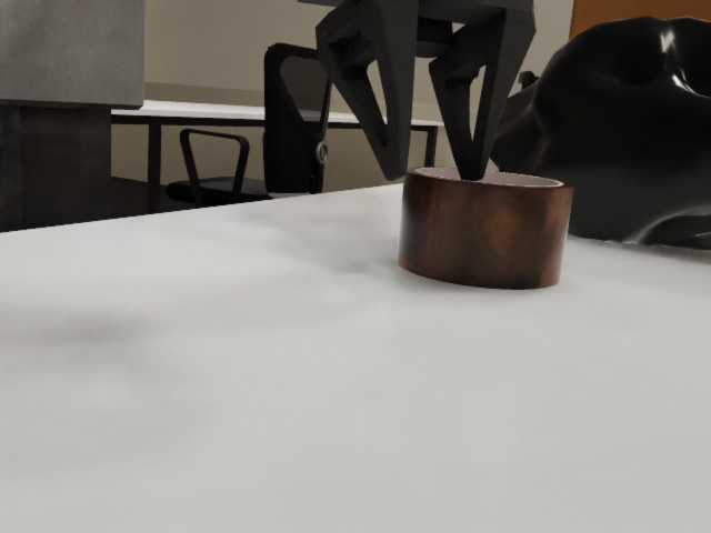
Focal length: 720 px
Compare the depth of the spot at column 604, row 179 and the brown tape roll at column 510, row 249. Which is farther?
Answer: the spot at column 604, row 179
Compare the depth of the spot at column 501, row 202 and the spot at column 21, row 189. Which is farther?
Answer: the spot at column 21, row 189
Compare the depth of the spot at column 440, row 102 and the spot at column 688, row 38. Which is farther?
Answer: the spot at column 688, row 38
